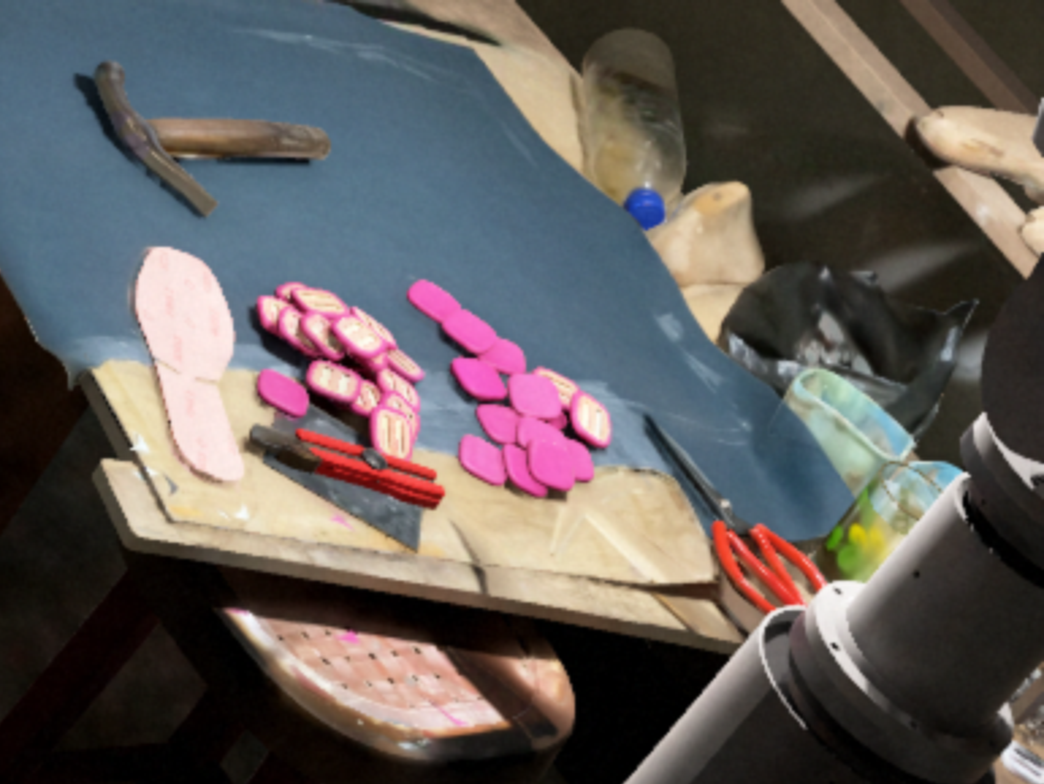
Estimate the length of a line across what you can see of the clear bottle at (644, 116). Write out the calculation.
Physical size ≈ 7.6 cm
Endpoints: (588, 123), (680, 113)
Size in pixels = √((680 − 588)² + (123 − 113)²) = 93 px
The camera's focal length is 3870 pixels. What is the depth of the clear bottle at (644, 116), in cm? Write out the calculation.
Depth = focal length × physical size / size in pixels = 3870 × 7.6 / 93 = 316.3 cm
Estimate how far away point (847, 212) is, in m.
3.271
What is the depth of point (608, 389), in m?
2.881
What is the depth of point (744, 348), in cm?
304.5
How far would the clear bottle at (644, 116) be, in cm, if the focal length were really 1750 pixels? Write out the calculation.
Depth = focal length × physical size / size in pixels = 1750 × 7.6 / 93 = 143.0 cm
